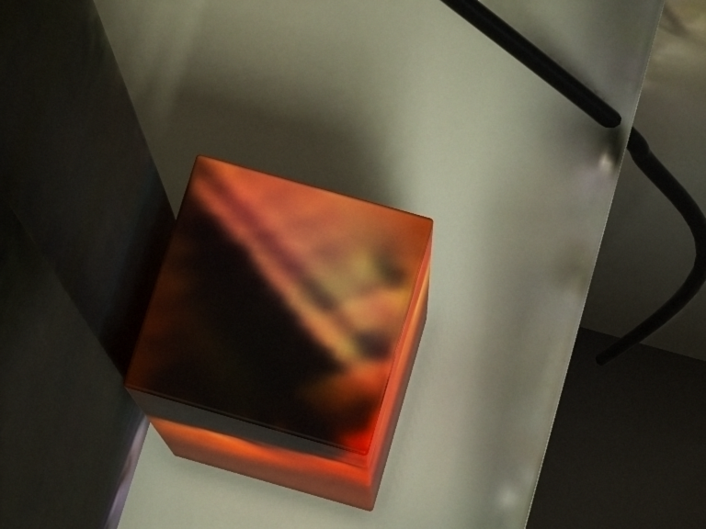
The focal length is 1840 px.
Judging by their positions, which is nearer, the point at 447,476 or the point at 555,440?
the point at 447,476

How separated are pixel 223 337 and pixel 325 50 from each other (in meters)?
0.22

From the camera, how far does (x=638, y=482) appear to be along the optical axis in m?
1.50

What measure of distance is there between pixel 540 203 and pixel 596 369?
29.84 inches

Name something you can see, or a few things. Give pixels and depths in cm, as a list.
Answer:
- cube (260,343): 61.9 cm

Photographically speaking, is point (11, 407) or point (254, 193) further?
point (254, 193)

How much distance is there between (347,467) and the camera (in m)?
0.65

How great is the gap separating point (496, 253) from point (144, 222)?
0.622ft

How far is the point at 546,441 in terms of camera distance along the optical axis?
2.488 ft

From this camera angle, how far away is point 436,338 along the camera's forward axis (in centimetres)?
77.0

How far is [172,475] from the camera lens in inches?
29.78

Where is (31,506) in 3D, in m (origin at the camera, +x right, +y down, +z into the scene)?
(-0.093, 0.070, 0.532)

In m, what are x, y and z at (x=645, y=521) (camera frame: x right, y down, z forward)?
(0.237, 0.208, 1.491)

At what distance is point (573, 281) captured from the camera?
77.6 cm

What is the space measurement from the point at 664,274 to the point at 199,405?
76.8cm

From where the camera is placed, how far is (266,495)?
754 mm

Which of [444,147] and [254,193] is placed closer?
[254,193]

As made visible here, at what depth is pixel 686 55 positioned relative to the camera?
0.96 metres
